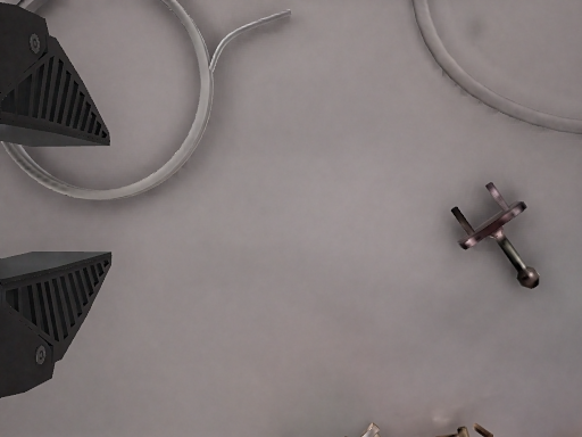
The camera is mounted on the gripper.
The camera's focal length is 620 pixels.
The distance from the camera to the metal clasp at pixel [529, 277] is 222 mm.
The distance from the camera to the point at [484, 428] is 233 mm.
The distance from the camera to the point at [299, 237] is 235 mm.
